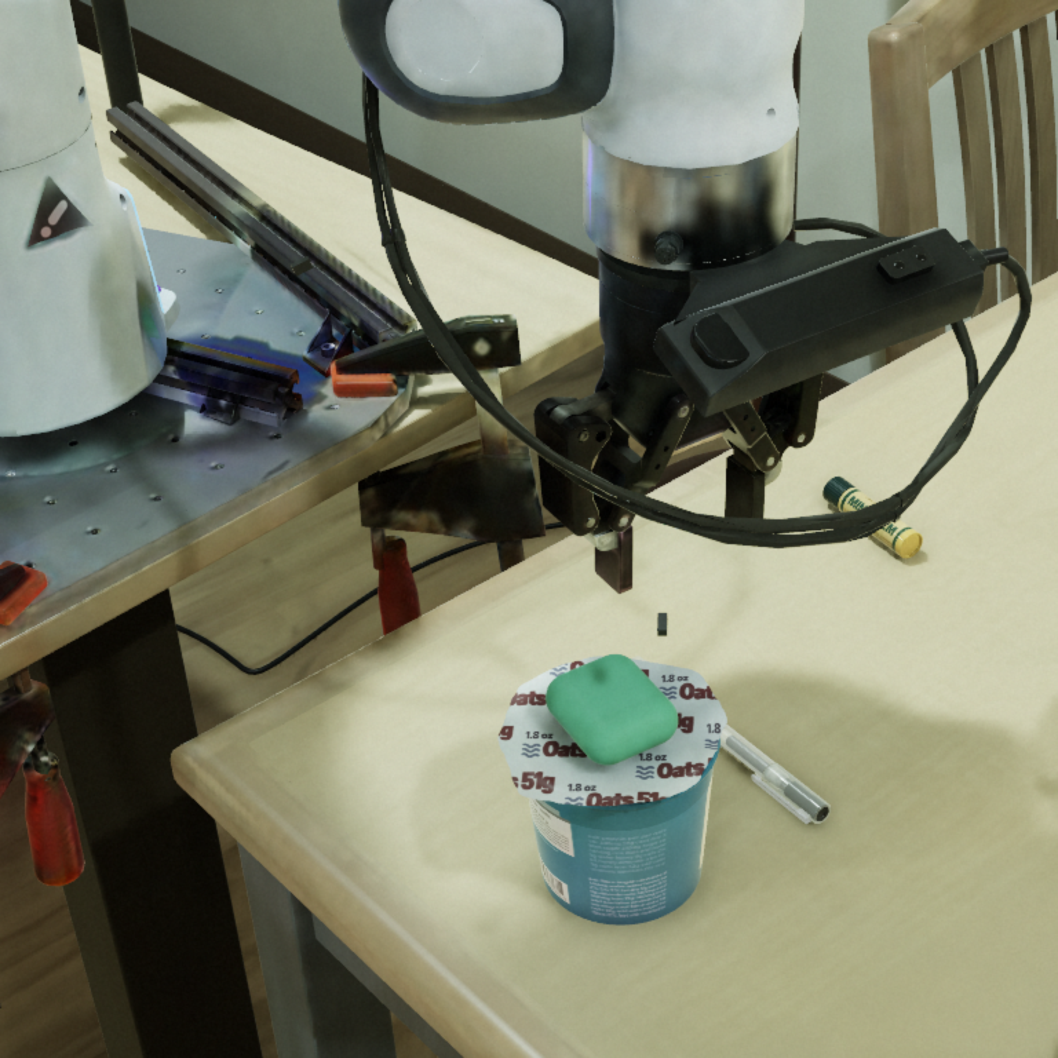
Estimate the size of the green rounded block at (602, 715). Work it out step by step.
Real size ≈ 4.2 cm
Edges: (574, 740), (648, 677)
Apparent size = √((648 - 574)² + (740 - 677)²) = 97 px
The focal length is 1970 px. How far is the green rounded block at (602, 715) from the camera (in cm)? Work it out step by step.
Depth = focal length × real size / apparent size = 1970 × 4.2 / 97 = 85.3 cm
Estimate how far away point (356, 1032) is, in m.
1.062
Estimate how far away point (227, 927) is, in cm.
134.3
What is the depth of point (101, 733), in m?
1.187
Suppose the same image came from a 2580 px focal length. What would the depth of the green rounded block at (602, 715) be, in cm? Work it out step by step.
Depth = focal length × real size / apparent size = 2580 × 4.2 / 97 = 111.7 cm
